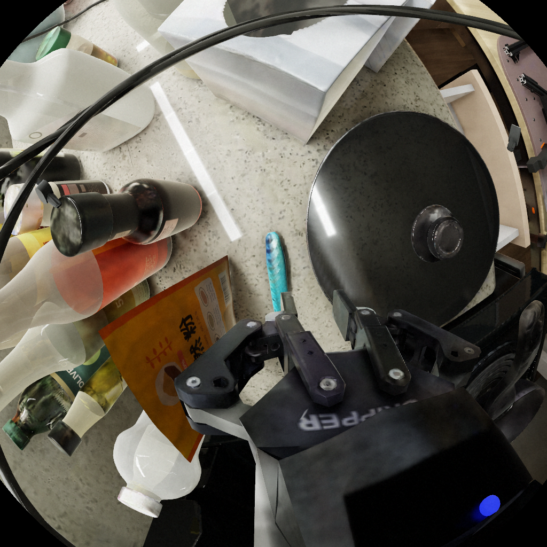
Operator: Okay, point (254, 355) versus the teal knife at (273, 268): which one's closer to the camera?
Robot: Point (254, 355) is the nearer one.
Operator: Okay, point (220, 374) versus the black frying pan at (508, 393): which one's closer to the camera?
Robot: Point (220, 374) is the nearer one.
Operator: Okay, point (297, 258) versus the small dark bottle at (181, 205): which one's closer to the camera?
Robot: The small dark bottle at (181, 205) is the nearer one.
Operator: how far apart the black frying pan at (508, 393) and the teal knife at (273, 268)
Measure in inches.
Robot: ~12.9 inches
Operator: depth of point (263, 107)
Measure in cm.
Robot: Somewhere near 15.7 centimeters.
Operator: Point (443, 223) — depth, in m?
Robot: Point (443, 223) sits about 0.167 meters away.
